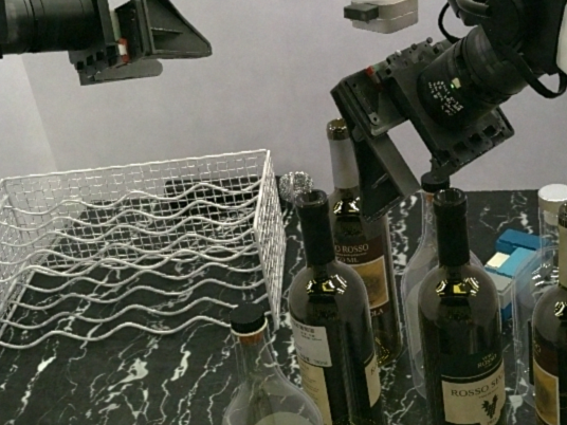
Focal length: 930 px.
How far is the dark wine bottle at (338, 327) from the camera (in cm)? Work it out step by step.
Actual span ≈ 7.3 cm
Edges: (293, 334), (371, 323)
Apparent span = √((371 - 293)² + (334 - 323)²) = 79 px
Distance from the camera = focal length × actual span / apparent span = 930 × 7.3 / 79 = 85.9 cm
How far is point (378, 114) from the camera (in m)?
0.704
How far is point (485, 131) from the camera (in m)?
0.740
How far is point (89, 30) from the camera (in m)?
0.820
